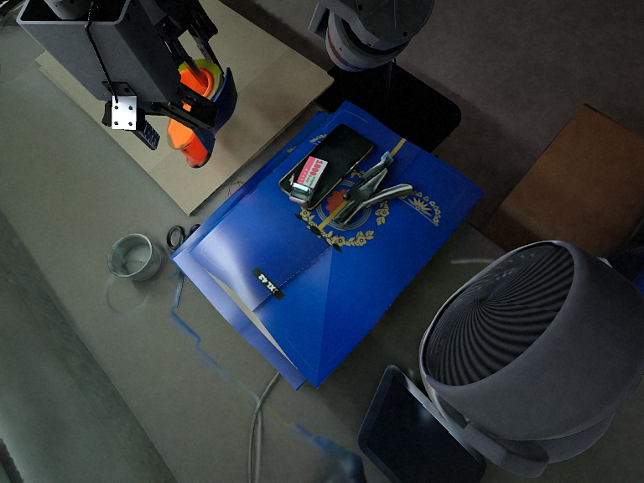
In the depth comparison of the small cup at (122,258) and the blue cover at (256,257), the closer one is the blue cover.
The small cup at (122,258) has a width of 8.1 cm.
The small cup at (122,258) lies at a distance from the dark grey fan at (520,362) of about 62.5 cm.
